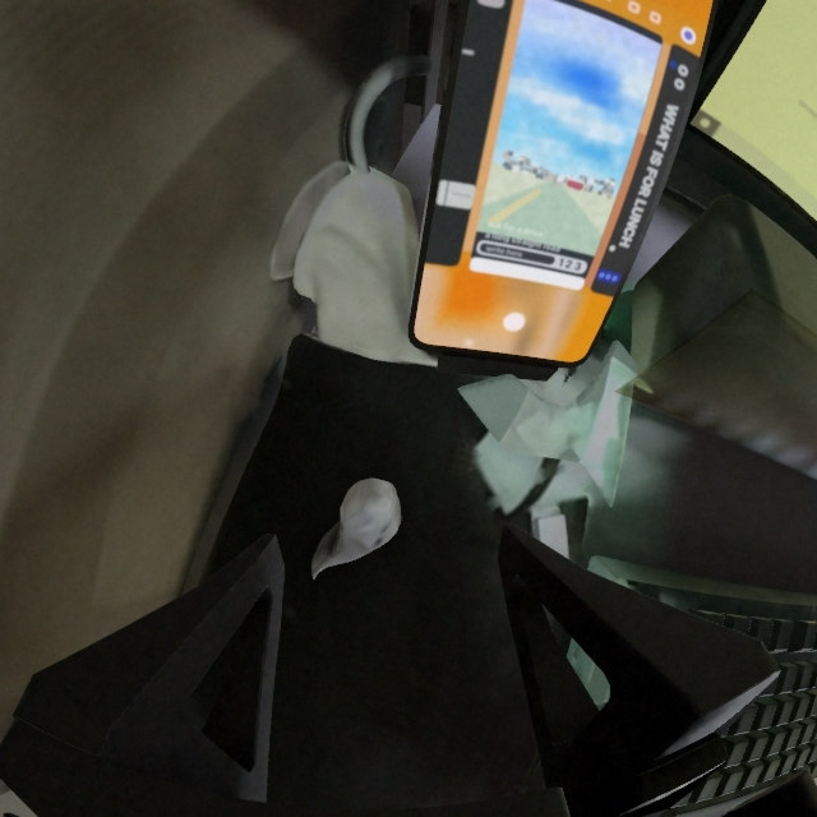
the crumpled white paper near (374, 522) forward separation from the jaw tips along the gripper's pointing direction: 20 mm
the pale green paper near (544, 423) side relative to gripper (left/right): Right
the pale green paper near (544, 423) up/down offset (gripper frame): 8 mm up
shift to point the fingers at the phone near (557, 185): 56 mm right, 100 mm up
